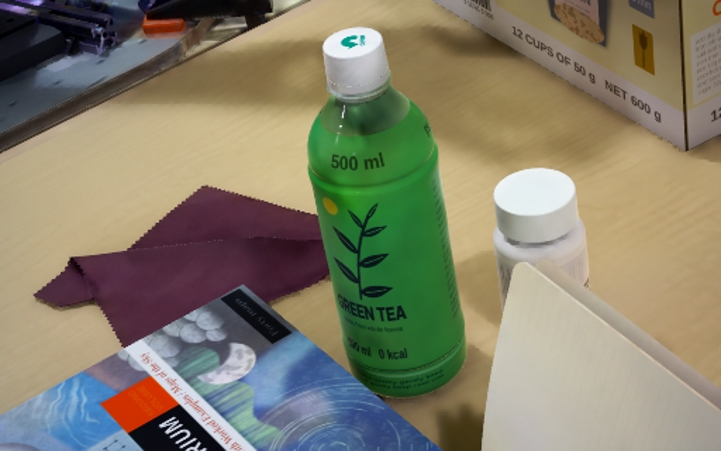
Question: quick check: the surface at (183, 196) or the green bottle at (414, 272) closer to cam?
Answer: the green bottle at (414, 272)

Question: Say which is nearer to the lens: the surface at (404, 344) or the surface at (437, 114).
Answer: the surface at (404, 344)

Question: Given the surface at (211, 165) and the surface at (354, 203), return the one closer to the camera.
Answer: the surface at (354, 203)

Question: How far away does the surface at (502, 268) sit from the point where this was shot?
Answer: 88.2 cm

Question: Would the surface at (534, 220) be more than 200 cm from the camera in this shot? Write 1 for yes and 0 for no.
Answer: 0

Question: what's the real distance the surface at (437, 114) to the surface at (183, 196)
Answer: 18.3 cm

